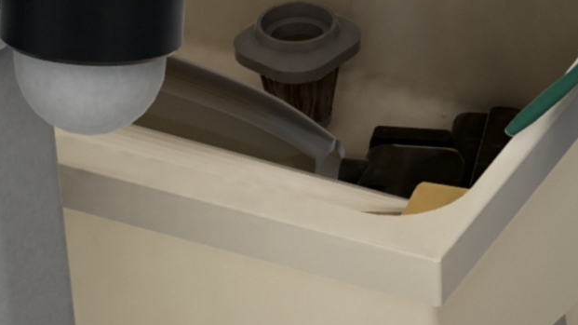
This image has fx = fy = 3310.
The distance from the camera to the grey vacuum filter at (297, 46) is 2.52m.
Relative to the camera, the surface at (125, 195) sits at a depth of 2.09m.
From the viewpoint of this photo, the surface at (387, 250) is 2.00m away.
